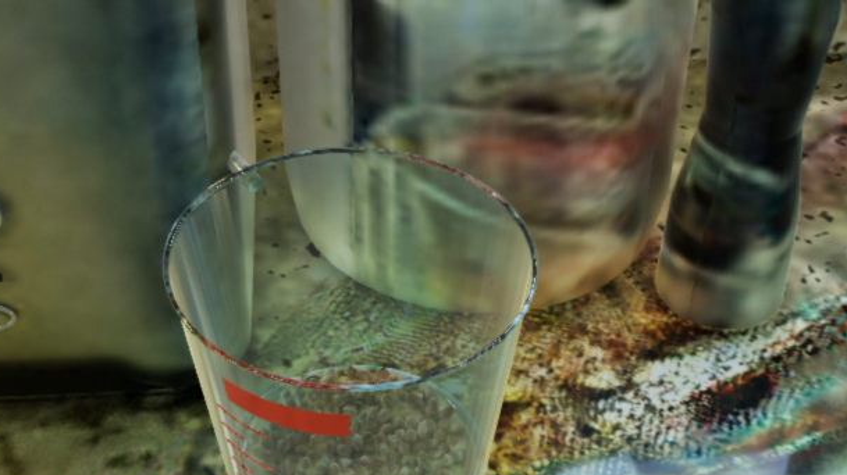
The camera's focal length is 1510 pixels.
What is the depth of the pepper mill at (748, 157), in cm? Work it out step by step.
Physical size ≈ 4.3 cm
Edge pixels: (689, 146), (800, 168)
Apparent size = √((800 − 689)² + (168 − 146)²) = 113 px
Depth = focal length × physical size / apparent size = 1510 × 4.3 / 113 = 57.5 cm
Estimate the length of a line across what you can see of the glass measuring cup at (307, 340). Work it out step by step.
Physical size ≈ 11.2 cm
Edge pixels: (172, 305), (504, 392)
Apparent size = √((504 − 172)² + (392 − 305)²) = 343 px
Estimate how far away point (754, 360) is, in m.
0.60
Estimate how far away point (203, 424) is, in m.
0.56
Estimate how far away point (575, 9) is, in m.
0.52
